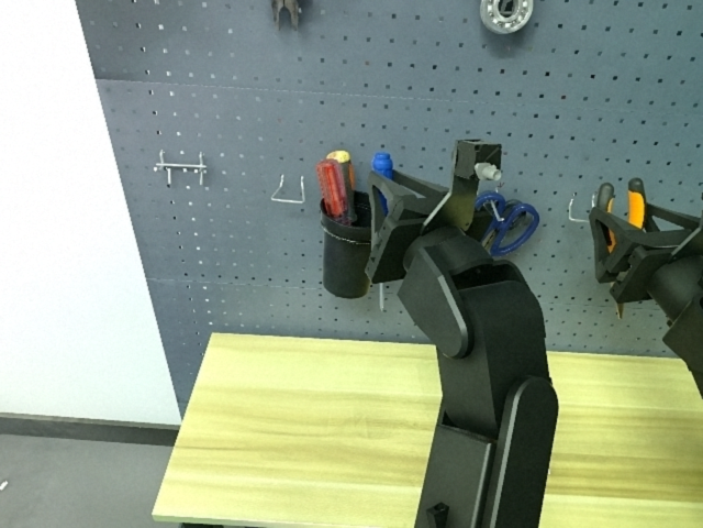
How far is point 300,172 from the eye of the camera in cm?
65.8

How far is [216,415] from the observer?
0.71 metres

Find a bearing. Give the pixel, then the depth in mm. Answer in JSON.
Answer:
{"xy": [487, 8], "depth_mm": 506}

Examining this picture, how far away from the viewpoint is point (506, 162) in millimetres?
638

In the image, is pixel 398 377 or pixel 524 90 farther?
pixel 398 377

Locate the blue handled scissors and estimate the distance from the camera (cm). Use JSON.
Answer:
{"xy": [515, 244], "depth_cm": 66.5}

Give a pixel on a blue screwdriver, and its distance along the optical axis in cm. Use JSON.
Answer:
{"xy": [382, 164], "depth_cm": 48.7}

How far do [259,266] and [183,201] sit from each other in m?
0.14

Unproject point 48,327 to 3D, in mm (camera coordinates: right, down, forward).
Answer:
(-639, 133, 1129)

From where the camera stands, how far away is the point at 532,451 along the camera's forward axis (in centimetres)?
36.0

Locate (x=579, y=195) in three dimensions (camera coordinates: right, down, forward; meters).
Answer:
(0.282, -0.085, 0.662)

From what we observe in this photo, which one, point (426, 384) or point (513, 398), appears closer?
point (513, 398)

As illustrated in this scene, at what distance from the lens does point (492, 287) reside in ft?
1.28

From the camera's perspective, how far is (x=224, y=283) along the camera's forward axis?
0.78 metres

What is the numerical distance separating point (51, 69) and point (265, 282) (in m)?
0.44

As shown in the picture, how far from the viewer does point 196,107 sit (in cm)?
61.1

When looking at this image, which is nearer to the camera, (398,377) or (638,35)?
(638,35)

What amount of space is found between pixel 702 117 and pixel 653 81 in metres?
0.08

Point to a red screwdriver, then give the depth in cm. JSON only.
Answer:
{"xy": [336, 210], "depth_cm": 59.9}

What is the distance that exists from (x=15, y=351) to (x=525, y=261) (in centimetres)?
110.2

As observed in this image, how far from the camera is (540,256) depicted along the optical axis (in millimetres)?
722
